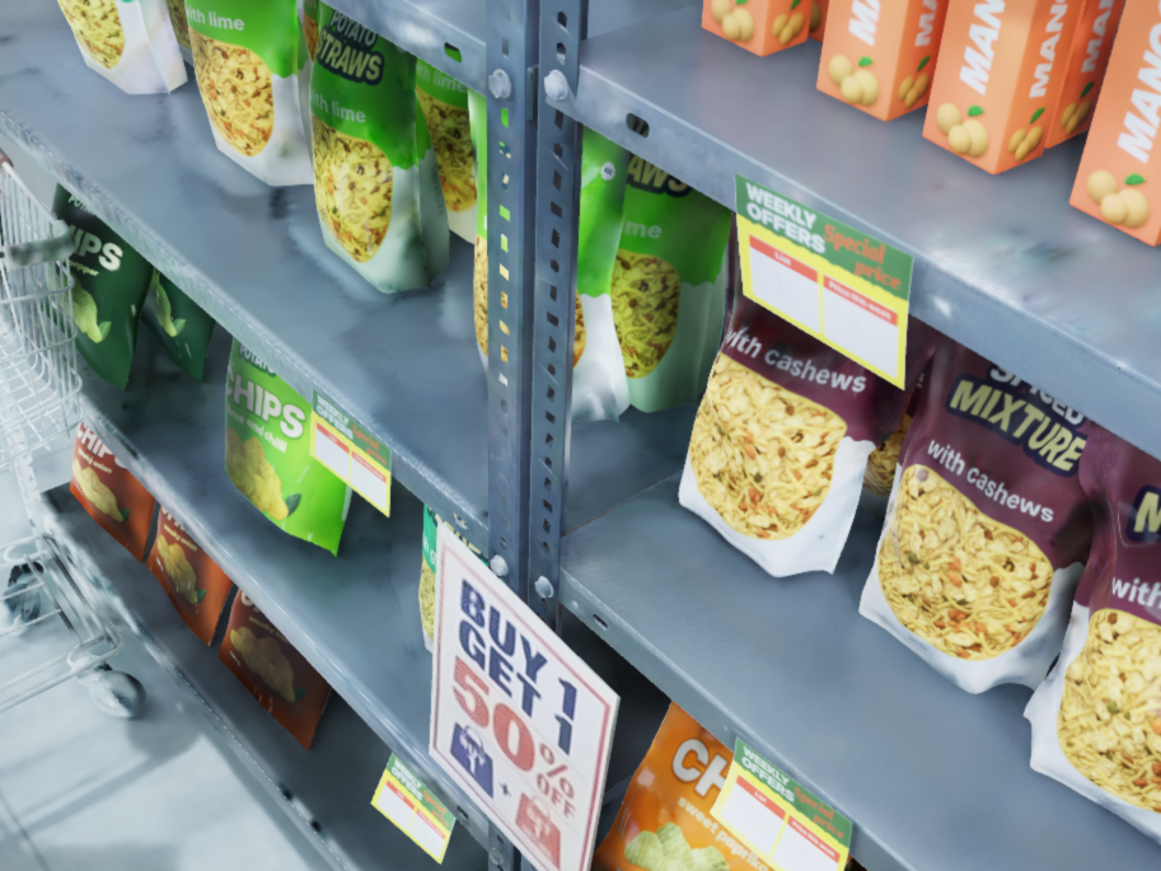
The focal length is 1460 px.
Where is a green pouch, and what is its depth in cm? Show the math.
Location: (382, 111)
Edges: (313, 152), (430, 136)
Span in pixels = √((430 - 313)² + (152 - 136)²) = 118 px
Real span ≈ 10.9 cm
Depth = focal length · real span / span in pixels = 1460 · 10.9 / 118 = 134.9 cm
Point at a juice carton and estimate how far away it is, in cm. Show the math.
Location: (979, 70)
Edges: (936, 66), (1059, 91)
Span in pixels = √((1059 - 936)² + (91 - 66)²) = 126 px
Real span ≈ 6.0 cm
Depth = focal length · real span / span in pixels = 1460 · 6.0 / 126 = 69.5 cm
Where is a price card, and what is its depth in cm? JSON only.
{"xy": [808, 266], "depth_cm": 70.6}
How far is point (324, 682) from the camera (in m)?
1.811
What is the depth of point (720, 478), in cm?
103.0
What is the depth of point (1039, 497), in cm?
85.7
